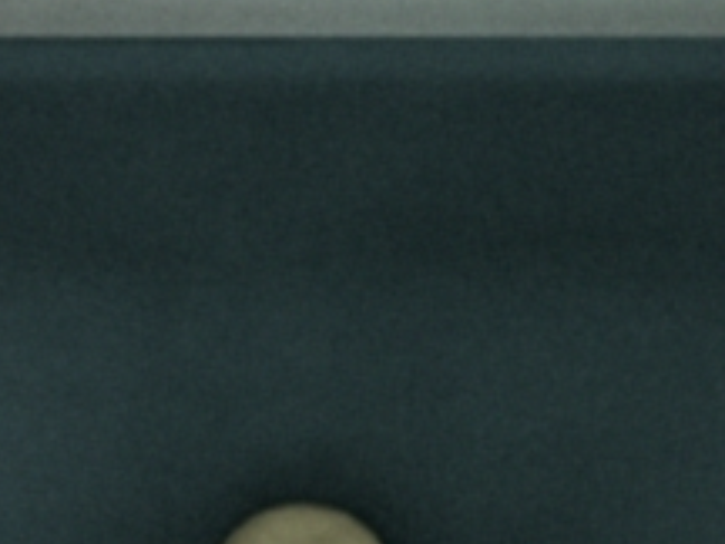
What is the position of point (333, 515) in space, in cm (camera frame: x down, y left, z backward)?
(2.4, 0.3, -18.1)

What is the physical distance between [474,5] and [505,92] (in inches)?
1.30

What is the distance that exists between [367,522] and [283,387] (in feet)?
0.054

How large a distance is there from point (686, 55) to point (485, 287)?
0.036m

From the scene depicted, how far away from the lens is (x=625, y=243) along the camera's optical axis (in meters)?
0.177

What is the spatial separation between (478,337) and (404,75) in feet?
0.124

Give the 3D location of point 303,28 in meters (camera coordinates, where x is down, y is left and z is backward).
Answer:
(-0.024, 0.006, -0.187)

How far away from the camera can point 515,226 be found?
0.571 feet

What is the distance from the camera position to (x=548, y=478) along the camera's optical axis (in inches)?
7.33

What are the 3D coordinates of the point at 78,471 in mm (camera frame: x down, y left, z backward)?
(20, 29, -185)

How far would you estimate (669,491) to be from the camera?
0.613 feet

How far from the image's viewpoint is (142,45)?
0.499 ft

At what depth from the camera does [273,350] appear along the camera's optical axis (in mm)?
183

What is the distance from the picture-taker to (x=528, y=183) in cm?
16.8

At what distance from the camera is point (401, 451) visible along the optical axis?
0.608ft

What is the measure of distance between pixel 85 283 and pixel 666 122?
2.30 inches

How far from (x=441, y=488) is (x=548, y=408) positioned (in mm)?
14

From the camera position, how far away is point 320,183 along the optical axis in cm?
16.7
